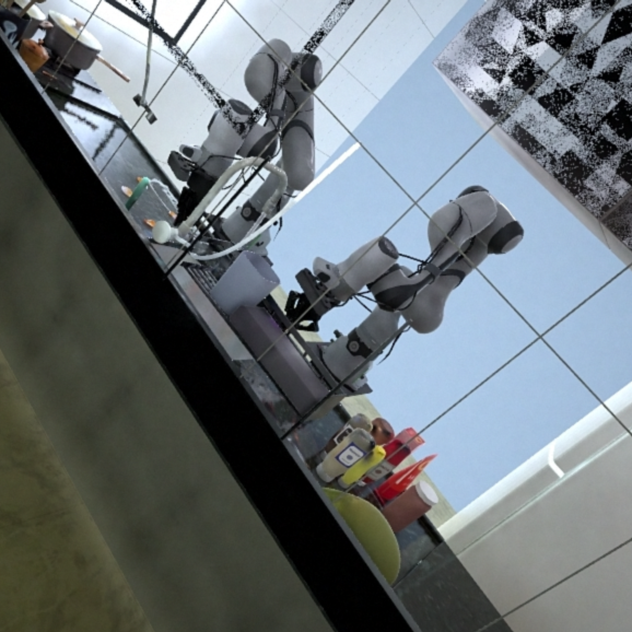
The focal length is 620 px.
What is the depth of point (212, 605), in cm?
194.2
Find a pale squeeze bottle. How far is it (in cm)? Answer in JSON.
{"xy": [358, 443], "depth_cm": 144.5}
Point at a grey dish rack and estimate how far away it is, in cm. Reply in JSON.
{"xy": [315, 413], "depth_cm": 122.1}
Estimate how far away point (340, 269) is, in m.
1.514
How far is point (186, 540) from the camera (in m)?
1.994
